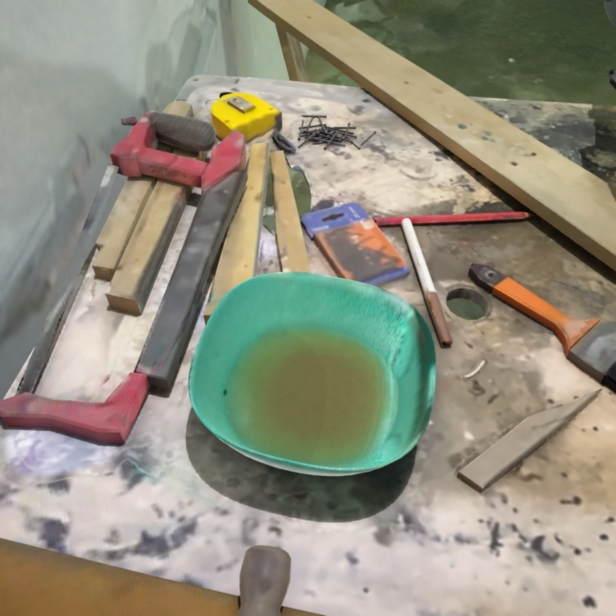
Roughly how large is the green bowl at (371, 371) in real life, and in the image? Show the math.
Physical span ~ 17.3 cm
Edge pixels: (194, 350), (434, 398)
Apparent span = sqrt((434 - 194)**2 + (398 - 350)**2) = 245 px
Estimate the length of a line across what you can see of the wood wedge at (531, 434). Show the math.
Physical span ~ 2.1 cm
Edge pixels: (521, 422), (539, 445)
Apparent span = sqrt((539 - 521)**2 + (445 - 422)**2) = 29 px
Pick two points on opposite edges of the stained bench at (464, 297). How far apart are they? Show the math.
Physical span ~ 3.8 cm
Edge pixels: (448, 291), (487, 306)
Apparent span = sqrt((487 - 448)**2 + (306 - 291)**2) = 42 px
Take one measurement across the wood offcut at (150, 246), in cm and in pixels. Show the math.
Physical span ~ 3.6 cm
Edge pixels: (130, 238), (166, 253)
Apparent span = sqrt((166 - 130)**2 + (253 - 238)**2) = 39 px
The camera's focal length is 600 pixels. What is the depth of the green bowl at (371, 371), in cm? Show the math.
Distance from the camera = focal length * physical span / apparent span = 600 * 17.3 / 245 = 42.4 cm
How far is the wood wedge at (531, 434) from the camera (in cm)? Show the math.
Distance from the camera = focal length * physical span / apparent span = 600 * 2.1 / 29 = 43.4 cm
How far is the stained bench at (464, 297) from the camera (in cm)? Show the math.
Distance from the camera = focal length * physical span / apparent span = 600 * 3.8 / 42 = 54.3 cm
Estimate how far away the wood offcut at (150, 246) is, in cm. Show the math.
Distance from the camera = focal length * physical span / apparent span = 600 * 3.6 / 39 = 55.4 cm
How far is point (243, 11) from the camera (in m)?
1.31
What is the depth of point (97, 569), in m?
0.35
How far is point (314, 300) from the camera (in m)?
0.49
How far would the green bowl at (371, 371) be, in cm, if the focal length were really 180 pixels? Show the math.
Distance from the camera = focal length * physical span / apparent span = 180 * 17.3 / 245 = 12.7 cm
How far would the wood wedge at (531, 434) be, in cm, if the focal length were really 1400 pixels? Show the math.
Distance from the camera = focal length * physical span / apparent span = 1400 * 2.1 / 29 = 101.4 cm
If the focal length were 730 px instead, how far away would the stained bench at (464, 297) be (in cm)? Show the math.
Distance from the camera = focal length * physical span / apparent span = 730 * 3.8 / 42 = 66.0 cm
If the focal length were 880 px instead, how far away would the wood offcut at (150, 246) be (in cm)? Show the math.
Distance from the camera = focal length * physical span / apparent span = 880 * 3.6 / 39 = 81.2 cm
